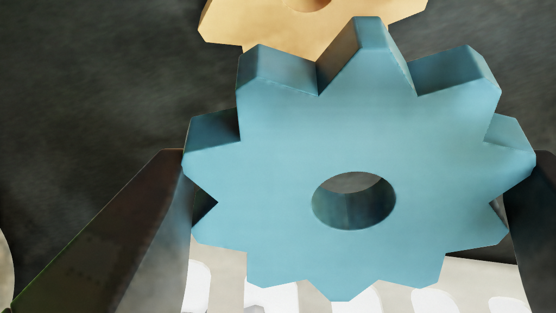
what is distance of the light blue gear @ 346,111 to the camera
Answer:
Looks like 7.0cm.
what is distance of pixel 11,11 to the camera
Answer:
Looks like 12.7cm.
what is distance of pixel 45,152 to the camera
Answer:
Looks like 15.7cm.
